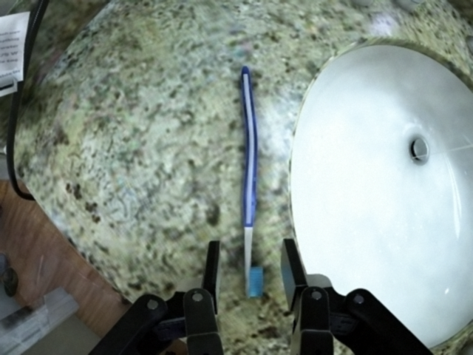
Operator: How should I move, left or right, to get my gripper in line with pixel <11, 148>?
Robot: left
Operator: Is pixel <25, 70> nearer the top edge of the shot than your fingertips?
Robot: yes
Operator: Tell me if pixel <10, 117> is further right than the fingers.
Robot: no
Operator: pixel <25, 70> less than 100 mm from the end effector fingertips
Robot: no
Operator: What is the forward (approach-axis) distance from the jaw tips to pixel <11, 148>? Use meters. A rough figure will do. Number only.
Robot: 0.04
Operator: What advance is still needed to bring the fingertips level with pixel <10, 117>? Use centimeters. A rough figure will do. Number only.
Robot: 3
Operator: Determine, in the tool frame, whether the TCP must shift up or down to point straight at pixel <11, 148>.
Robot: up
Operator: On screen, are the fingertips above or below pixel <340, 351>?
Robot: above
